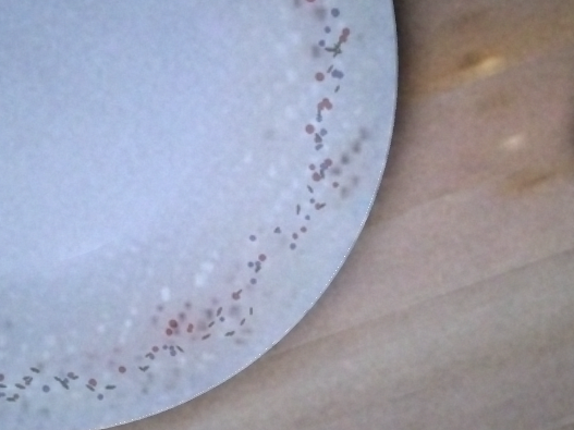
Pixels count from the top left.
The distance from the camera to point x=55, y=52 comes out to 25.5 centimetres.
The distance from the camera to point x=304, y=97 comes out to 25.0 centimetres.
The distance from the camera to point x=290, y=20 comes out to 24.3 centimetres.
The distance from the camera to point x=345, y=144 comes out to 25.1 centimetres.
The distance from the camera to point x=351, y=247 comes out to 26.0 centimetres.
The distance from the camera to point x=51, y=299 comes out to 28.1 centimetres.
